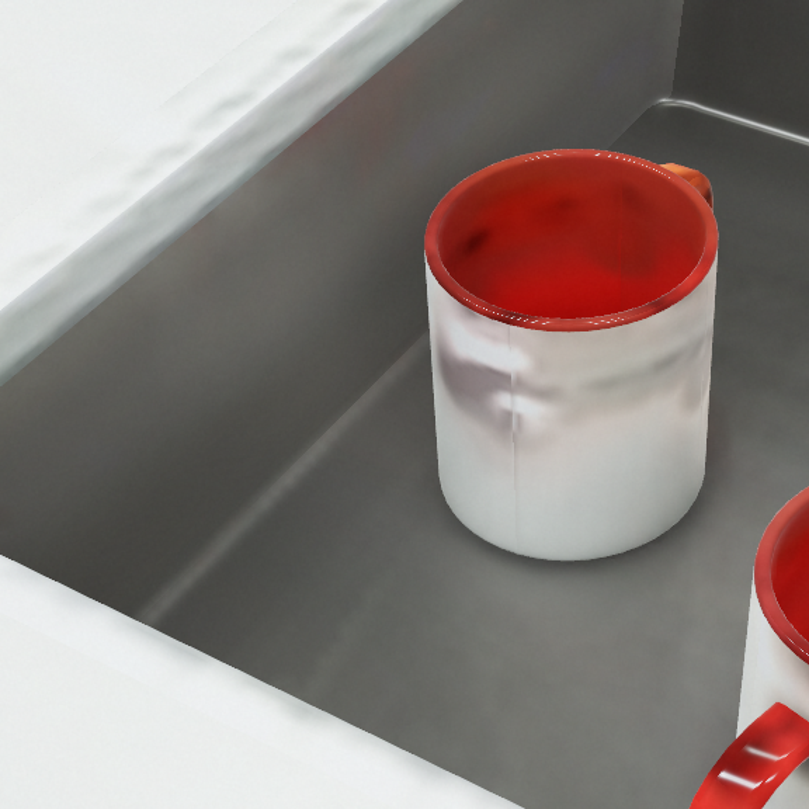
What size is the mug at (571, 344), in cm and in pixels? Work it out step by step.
Real span ≈ 12.4 cm
Opposite edges: (571, 148), (571, 560)
Apparent span = 560 − 148 = 412 px
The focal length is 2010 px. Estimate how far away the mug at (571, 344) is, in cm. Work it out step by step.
Distance from the camera = focal length × real span ÷ apparent span = 2010 × 12.4 ÷ 412 = 60.5 cm
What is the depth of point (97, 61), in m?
0.543
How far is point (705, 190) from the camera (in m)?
0.635
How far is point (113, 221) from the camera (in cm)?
49.1
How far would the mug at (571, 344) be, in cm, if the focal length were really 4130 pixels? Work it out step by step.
Distance from the camera = focal length × real span ÷ apparent span = 4130 × 12.4 ÷ 412 = 124.3 cm
